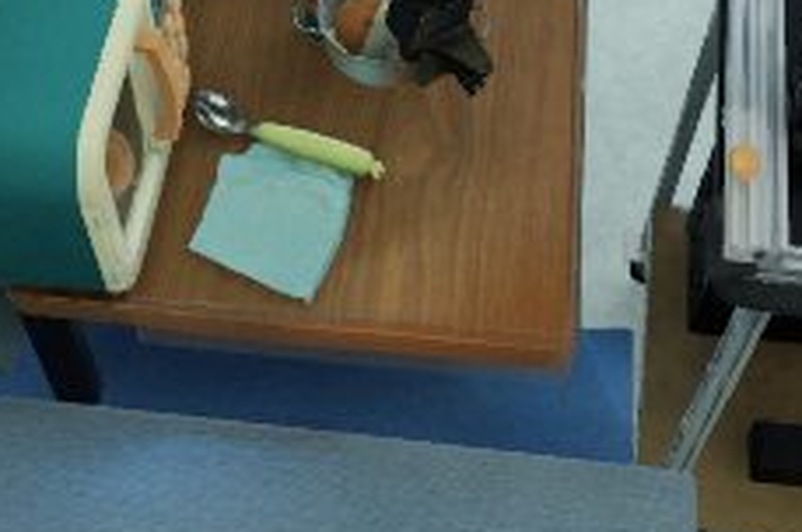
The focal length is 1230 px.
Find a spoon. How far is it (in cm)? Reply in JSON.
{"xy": [351, 159], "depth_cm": 89.1}
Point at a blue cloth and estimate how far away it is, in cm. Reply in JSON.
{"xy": [264, 204], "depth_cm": 88.2}
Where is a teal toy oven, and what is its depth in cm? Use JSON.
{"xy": [33, 78], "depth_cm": 75.1}
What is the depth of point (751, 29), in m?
0.964
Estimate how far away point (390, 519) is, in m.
0.686
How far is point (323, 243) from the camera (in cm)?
86.1
